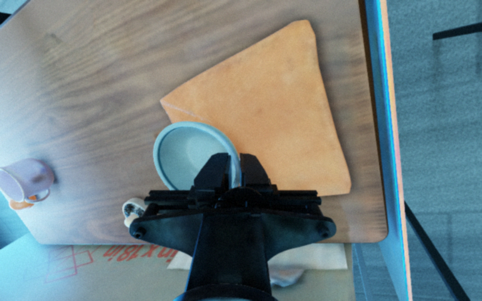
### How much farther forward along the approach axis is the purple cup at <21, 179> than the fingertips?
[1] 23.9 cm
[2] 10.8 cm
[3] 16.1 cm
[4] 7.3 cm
2

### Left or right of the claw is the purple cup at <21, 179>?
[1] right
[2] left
2

